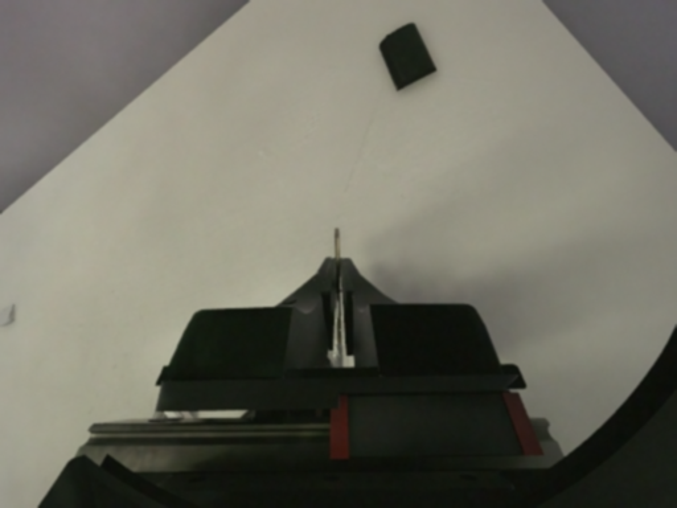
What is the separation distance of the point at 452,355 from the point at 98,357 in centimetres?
49.5

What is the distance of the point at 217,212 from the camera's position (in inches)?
10.93

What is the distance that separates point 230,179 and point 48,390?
47.4cm

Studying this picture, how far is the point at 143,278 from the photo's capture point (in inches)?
12.08

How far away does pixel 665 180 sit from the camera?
14.8cm

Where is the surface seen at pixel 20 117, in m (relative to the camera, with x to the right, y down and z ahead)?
(-0.566, -0.244, 0.370)

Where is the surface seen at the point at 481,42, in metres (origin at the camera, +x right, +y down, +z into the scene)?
(0.137, -0.202, 0.199)

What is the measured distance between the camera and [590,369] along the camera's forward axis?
0.147 metres

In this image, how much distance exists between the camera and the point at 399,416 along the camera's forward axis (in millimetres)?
33

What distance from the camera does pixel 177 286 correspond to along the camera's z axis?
0.283m

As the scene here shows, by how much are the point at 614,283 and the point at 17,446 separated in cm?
82.5

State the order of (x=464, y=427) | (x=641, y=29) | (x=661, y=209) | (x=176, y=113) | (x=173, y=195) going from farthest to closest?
1. (x=176, y=113)
2. (x=173, y=195)
3. (x=641, y=29)
4. (x=661, y=209)
5. (x=464, y=427)

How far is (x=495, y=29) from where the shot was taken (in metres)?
0.197

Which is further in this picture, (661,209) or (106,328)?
(106,328)

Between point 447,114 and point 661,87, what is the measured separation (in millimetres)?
164

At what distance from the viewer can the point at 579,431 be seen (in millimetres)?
145

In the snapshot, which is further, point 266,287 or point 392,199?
point 266,287

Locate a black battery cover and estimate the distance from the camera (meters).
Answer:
(409,42), 0.213 meters
